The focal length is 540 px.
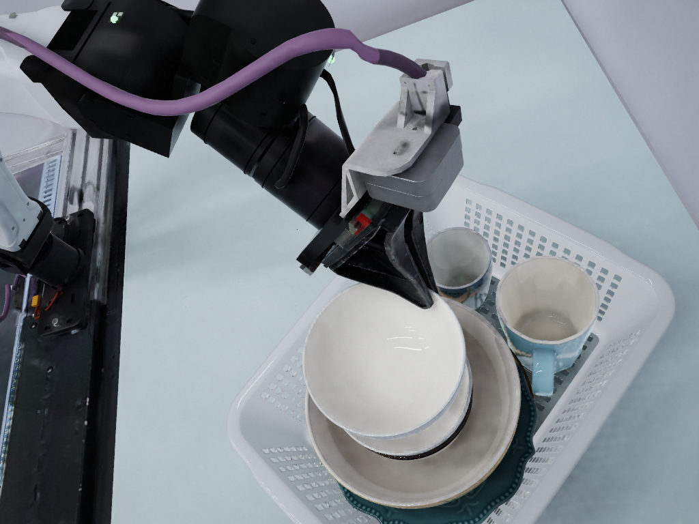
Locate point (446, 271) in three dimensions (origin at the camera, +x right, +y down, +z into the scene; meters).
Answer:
(0.107, 0.010, 0.604)

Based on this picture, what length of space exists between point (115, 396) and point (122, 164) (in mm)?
406

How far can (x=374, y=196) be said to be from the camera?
28.7 centimetres

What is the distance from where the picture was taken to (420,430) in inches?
14.50

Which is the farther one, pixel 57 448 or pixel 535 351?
pixel 57 448

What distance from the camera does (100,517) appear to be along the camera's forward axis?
63.9 centimetres

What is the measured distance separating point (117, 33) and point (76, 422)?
1.780 ft

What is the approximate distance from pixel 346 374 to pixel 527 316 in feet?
0.758

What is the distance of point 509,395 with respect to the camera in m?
0.471

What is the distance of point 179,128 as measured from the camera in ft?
1.110

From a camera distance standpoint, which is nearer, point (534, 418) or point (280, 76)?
point (280, 76)

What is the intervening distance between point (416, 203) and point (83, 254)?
673mm

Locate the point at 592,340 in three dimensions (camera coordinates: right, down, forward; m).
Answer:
(0.244, 0.079, 0.548)

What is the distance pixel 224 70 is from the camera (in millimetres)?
286

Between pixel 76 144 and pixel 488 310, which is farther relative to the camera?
pixel 76 144

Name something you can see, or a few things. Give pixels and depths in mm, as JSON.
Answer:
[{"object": "small white bowl", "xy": [379, 372], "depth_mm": 441}, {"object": "light blue mug", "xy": [567, 310], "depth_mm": 540}]

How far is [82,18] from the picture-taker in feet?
1.062

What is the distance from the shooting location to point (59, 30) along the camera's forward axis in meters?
0.322
